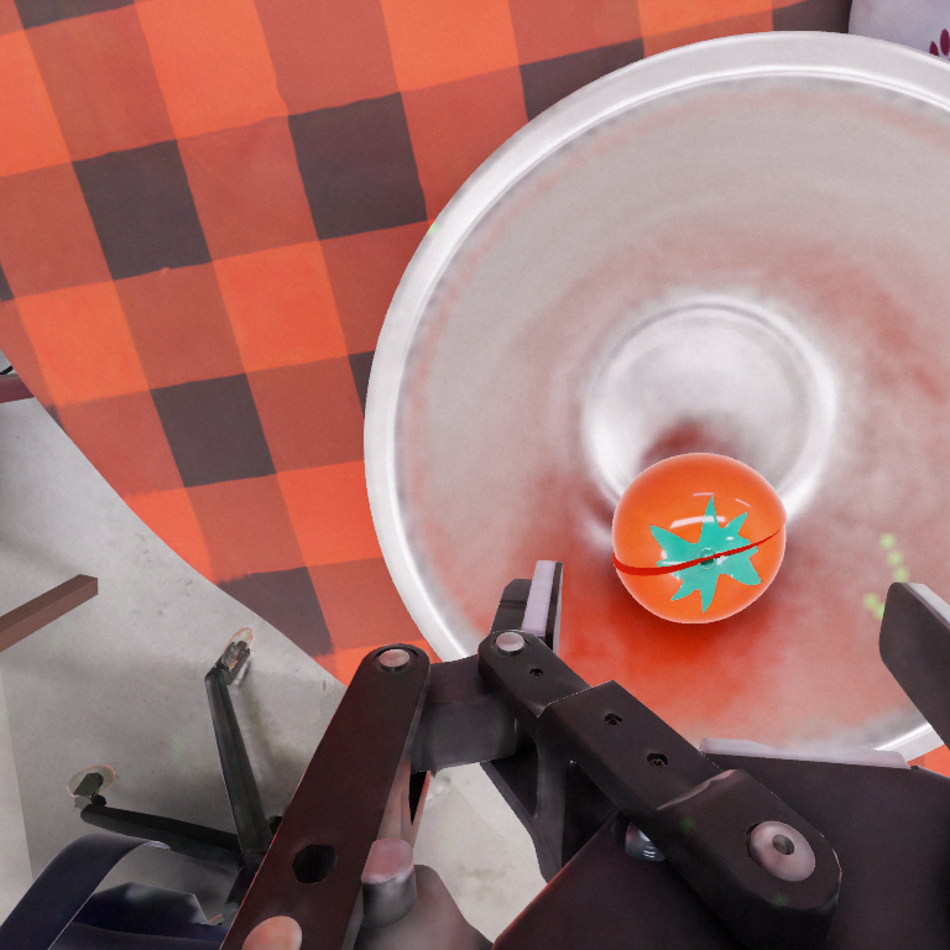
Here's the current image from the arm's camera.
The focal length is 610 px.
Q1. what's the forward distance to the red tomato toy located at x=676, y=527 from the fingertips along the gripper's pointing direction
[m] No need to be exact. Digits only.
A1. 0.03

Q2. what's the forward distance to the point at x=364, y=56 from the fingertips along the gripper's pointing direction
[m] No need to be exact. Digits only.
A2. 0.08

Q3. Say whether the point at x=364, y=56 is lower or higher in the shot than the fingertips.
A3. higher

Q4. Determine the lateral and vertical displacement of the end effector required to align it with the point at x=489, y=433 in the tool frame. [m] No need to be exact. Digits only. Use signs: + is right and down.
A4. [-0.07, -0.03]

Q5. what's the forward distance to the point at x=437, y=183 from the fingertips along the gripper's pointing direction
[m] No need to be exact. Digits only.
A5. 0.08

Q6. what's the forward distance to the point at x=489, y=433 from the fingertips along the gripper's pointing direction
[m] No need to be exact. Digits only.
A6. 0.05

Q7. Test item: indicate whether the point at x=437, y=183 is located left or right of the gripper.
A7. left

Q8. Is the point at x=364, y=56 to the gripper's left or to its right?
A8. left

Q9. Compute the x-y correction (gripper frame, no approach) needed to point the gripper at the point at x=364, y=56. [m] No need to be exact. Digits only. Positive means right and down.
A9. [-0.11, -0.15]

